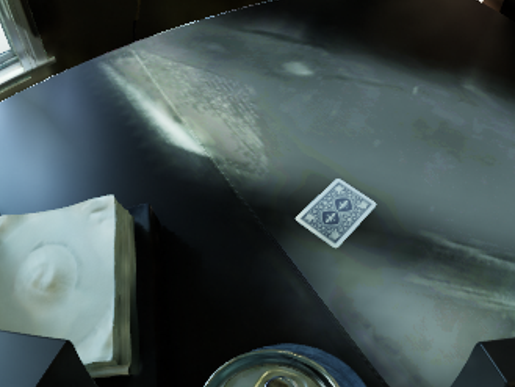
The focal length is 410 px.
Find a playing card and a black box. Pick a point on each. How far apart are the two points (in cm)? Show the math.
Playing card: at (334, 212), depth ≈ 49.2 cm
Black box: at (149, 317), depth ≈ 36.8 cm
Difference in the image plane ≈ 21.6 cm
Depth difference = 49.2 − 36.8 = 12.4 cm
Straight-line distance = √(difference in the image plane² + depth difference²) = √(21.6² + 12.4²) = 24.9 cm
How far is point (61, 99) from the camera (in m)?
0.618
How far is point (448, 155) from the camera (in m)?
0.561
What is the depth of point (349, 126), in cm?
58.7
